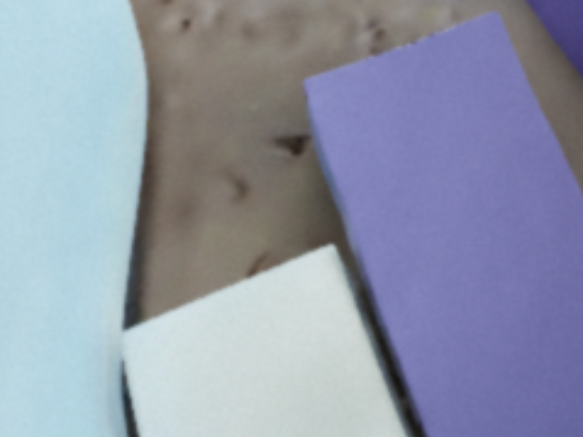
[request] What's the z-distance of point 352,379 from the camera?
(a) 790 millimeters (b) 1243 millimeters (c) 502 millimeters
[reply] (c)
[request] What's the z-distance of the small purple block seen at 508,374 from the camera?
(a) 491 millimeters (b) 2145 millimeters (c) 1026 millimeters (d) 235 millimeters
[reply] (a)
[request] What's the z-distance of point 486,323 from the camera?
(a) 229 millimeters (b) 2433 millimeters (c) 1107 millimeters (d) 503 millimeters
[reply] (d)
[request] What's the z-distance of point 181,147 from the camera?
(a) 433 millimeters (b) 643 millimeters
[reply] (b)
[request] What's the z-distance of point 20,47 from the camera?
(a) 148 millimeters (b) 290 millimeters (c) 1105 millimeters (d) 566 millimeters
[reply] (d)
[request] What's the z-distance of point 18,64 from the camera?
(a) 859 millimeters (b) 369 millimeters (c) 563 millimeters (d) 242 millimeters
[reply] (c)
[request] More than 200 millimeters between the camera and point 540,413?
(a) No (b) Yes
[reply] (b)
